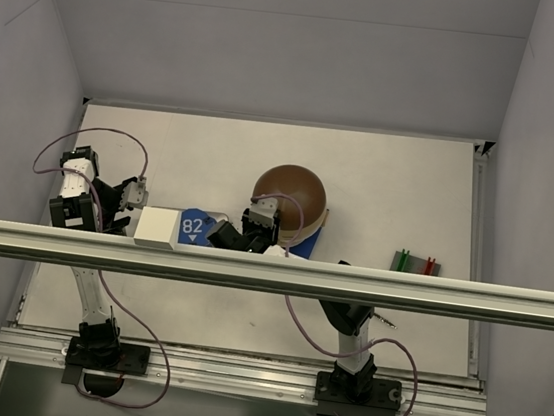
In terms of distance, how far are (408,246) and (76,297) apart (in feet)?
2.84

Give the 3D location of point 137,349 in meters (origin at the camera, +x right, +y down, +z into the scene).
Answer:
(-0.339, 0.345, 2.295)

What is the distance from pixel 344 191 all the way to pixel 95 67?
2.569 feet

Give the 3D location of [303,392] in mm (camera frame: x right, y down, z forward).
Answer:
(64, 440, 2254)

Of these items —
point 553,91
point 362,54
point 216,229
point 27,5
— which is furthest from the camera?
point 362,54

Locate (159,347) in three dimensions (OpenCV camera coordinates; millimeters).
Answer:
(-292, 347, 2343)

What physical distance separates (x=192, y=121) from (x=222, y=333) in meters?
0.67

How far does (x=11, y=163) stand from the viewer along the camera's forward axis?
228.4 cm

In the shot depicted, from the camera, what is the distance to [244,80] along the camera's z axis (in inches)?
102.01

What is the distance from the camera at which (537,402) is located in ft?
5.36

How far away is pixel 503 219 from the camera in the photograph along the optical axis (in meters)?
2.33

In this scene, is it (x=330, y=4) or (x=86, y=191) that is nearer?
(x=86, y=191)

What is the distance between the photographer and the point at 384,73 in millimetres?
2478

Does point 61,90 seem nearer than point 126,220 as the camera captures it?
No

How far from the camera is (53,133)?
254.8 cm

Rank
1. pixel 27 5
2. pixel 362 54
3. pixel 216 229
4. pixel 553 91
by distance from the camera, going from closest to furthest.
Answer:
pixel 553 91 → pixel 216 229 → pixel 27 5 → pixel 362 54

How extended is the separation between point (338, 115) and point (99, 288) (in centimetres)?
90.1

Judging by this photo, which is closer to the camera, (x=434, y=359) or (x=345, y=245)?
(x=434, y=359)

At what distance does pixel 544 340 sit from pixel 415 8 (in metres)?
0.95

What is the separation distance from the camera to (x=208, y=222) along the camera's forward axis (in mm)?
2450

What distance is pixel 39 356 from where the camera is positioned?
90.96 inches

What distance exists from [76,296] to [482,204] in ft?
3.60
